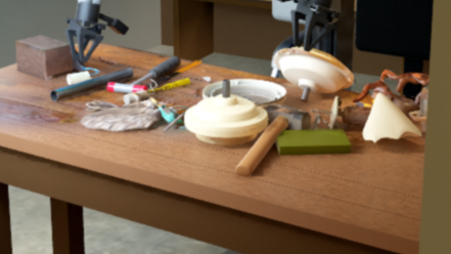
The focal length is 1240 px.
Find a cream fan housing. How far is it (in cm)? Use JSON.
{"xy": [227, 128], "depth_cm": 261.3}
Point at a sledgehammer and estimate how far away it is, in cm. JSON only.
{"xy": [277, 118], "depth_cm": 271.6}
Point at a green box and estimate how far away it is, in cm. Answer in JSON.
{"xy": [326, 138], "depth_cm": 263.1}
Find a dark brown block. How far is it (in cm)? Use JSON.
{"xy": [55, 62], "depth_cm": 312.3}
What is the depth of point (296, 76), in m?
2.93
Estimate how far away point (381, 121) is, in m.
2.61
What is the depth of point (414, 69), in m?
4.20
